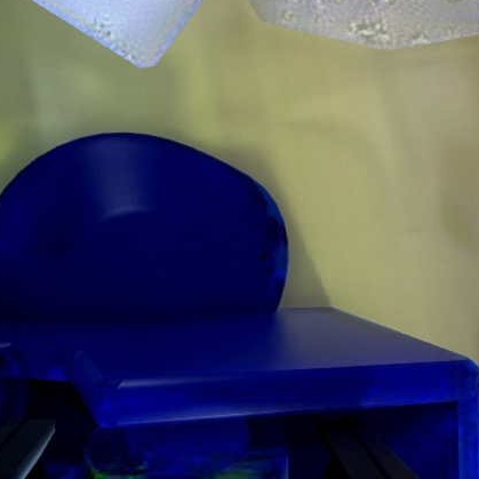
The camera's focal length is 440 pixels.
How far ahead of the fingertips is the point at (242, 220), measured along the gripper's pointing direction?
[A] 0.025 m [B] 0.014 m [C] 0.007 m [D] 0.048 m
D
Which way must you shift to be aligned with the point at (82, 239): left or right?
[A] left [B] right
A
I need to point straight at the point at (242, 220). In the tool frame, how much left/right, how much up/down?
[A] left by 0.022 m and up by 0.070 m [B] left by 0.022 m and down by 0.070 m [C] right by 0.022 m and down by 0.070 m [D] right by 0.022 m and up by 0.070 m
D
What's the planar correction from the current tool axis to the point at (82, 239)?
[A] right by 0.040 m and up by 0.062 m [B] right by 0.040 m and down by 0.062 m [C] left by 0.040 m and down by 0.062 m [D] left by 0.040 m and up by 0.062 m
D
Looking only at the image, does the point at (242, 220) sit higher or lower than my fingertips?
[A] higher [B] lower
A
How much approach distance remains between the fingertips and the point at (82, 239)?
0.023 m
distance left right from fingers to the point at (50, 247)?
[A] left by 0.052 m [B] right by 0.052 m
A
